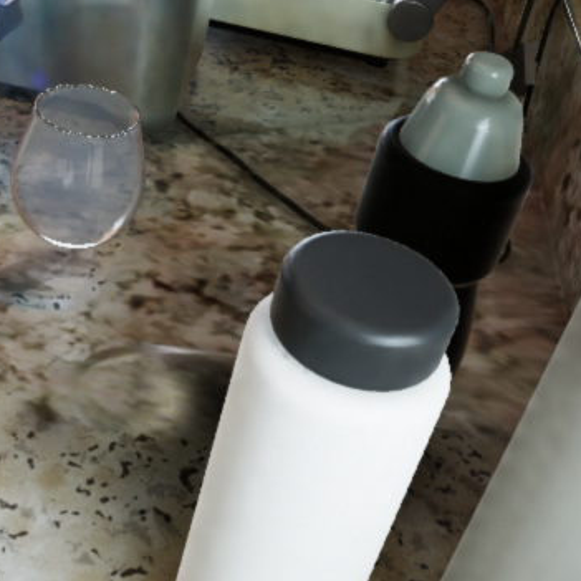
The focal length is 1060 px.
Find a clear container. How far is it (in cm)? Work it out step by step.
Pixel: (68, 182)
Opposite edges: (77, 84), (77, 249)
Apparent size = 249 - 84 = 165 px
Actual size ≈ 10.7 cm
Distance = focal length × actual size / apparent size = 1060 × 10.7 / 165 = 68.7 cm
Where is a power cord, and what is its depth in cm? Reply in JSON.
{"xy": [220, 148], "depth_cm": 81.5}
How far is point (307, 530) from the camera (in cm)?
35.5
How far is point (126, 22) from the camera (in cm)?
76.3
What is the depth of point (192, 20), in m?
0.78
